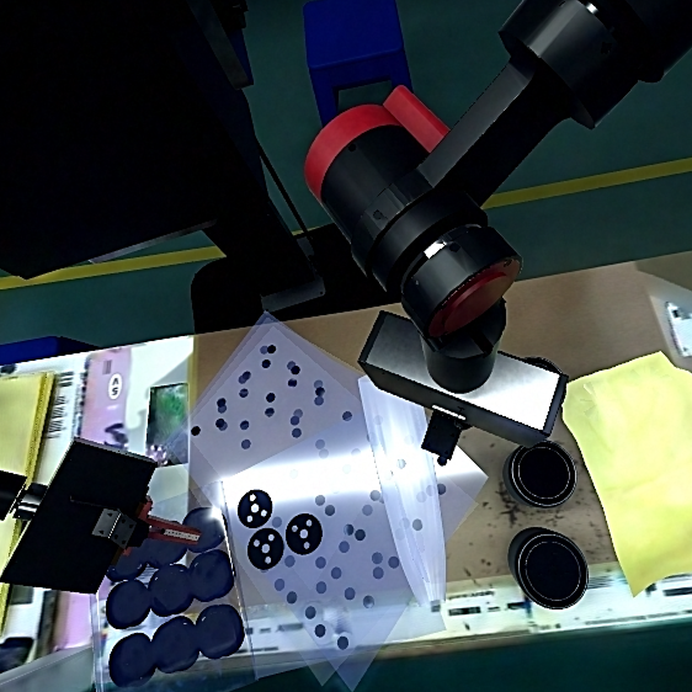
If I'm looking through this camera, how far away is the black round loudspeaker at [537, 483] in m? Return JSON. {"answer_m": 0.459}
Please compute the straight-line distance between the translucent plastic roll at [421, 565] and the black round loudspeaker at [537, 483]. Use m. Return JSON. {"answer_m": 0.156}
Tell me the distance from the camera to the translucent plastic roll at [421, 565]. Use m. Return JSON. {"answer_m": 0.501}
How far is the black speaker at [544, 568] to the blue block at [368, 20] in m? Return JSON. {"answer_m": 1.430}
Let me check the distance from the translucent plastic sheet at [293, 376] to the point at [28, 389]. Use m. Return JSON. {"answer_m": 0.400}
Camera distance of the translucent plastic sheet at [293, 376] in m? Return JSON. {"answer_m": 0.649}
